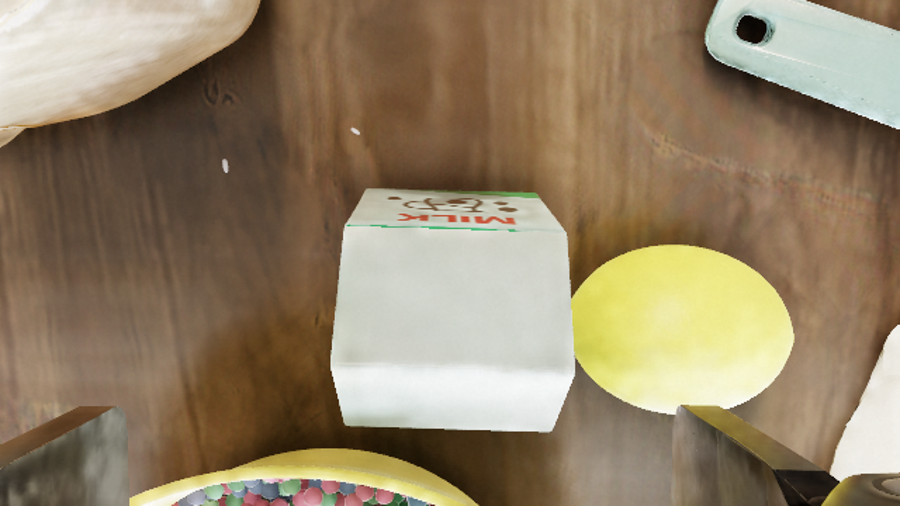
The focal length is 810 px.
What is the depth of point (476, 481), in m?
0.261
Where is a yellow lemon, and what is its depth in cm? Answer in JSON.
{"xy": [678, 329], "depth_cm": 20.1}
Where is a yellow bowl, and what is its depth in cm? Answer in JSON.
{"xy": [412, 481], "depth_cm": 20.3}
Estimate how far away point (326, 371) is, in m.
0.251
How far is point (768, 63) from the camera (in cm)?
21.7
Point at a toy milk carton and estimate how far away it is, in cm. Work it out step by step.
Pixel: (487, 316)
Edges: (336, 306), (572, 313)
Size in pixels = sqrt((572 - 336)^2 + (313 - 306)^2) = 236 px
Real size ≈ 5.1 cm
Distance = focal length * real size / size in pixels = 810 * 5.1 / 236 = 17.5 cm
